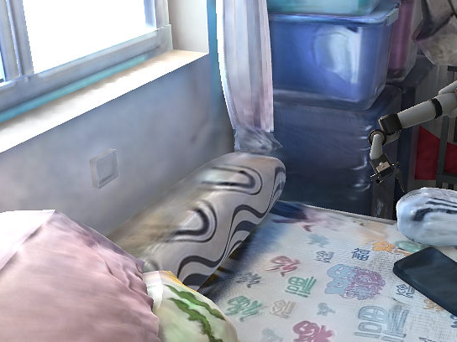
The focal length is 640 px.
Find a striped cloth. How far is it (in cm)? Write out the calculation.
Location: (440, 220)
Edge pixels: (444, 246), (449, 189)
Apparent size = √((449 − 444)² + (246 − 189)²) = 57 px
True size ≈ 18.0 cm
Depth = focal length × true size ÷ apparent size = 640 × 18.0 ÷ 57 = 202.1 cm
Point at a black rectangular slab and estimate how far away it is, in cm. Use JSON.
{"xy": [419, 272], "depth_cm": 180.6}
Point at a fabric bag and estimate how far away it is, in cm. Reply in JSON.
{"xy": [450, 33], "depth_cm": 240.6}
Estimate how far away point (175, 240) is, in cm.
171.9
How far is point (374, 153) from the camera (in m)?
2.022
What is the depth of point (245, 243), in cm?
202.3
